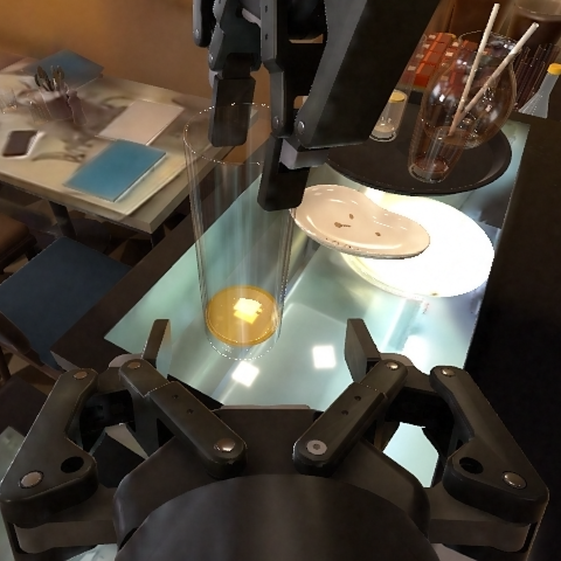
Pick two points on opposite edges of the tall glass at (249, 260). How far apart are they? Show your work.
Physical span ≈ 16.7 cm
Edge pixels: (231, 102), (260, 356)
Apparent span = √((260 − 231)² + (356 − 102)²) = 256 px
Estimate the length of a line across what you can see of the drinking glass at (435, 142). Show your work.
Physical span ≈ 7.9 cm
Edge pixels: (413, 131), (461, 155)
Apparent span = √((461 − 413)² + (155 − 131)²) = 54 px
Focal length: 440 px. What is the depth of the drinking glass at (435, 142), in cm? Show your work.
Distance from the camera = focal length × physical span ÷ apparent span = 440 × 7.9 ÷ 54 = 64.4 cm
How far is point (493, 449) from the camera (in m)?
0.123
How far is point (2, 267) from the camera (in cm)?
171.7
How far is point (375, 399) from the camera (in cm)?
13.9
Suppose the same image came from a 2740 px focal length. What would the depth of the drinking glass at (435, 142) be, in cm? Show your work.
Distance from the camera = focal length × physical span ÷ apparent span = 2740 × 7.9 ÷ 54 = 400.9 cm
